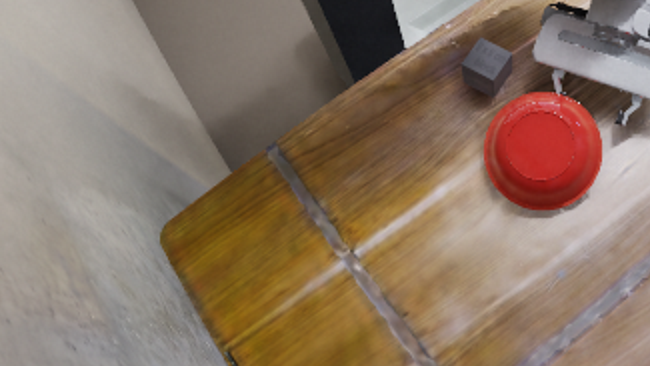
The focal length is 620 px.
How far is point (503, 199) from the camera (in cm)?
84.8
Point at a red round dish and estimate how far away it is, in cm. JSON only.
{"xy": [553, 137], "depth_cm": 78.3}
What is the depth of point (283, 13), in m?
2.045
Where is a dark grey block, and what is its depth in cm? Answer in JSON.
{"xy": [481, 63], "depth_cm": 85.8}
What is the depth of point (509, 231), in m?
0.833
